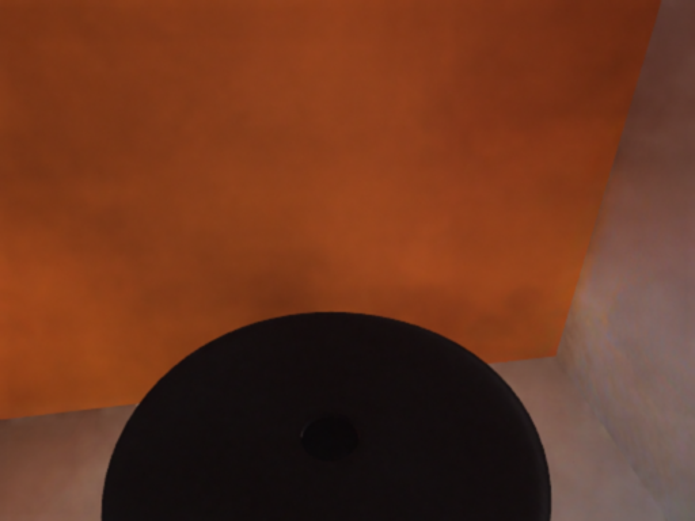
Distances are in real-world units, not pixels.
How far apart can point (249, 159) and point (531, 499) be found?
15.4cm

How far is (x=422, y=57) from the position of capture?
18.6 centimetres

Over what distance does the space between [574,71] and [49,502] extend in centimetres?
28.8

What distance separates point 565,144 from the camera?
21.4cm

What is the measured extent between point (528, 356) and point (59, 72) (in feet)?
0.864

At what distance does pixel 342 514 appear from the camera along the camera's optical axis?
0.308ft

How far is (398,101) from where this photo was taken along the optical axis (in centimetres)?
19.4

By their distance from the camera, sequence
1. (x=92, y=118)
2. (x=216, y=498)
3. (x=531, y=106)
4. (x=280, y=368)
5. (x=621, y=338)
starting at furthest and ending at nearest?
1. (x=621, y=338)
2. (x=531, y=106)
3. (x=92, y=118)
4. (x=280, y=368)
5. (x=216, y=498)

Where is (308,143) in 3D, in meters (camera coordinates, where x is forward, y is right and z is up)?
(0.198, -0.016, 0.047)

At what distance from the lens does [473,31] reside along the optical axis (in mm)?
184

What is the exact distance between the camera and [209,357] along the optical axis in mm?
130

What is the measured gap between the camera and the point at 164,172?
0.197m

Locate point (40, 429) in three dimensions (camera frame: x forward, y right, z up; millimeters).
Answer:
(251, -156, -86)

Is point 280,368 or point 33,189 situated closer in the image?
point 280,368

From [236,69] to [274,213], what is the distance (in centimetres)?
6.0

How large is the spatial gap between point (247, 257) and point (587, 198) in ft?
0.524

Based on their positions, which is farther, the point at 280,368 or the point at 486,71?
the point at 486,71

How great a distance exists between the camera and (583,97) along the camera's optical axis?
203 millimetres

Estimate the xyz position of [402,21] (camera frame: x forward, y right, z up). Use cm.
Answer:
(17.8, 2.0, 8.6)

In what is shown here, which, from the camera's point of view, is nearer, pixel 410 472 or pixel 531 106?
pixel 410 472

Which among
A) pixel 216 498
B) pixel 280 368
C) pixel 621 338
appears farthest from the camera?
pixel 621 338

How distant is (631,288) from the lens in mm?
217
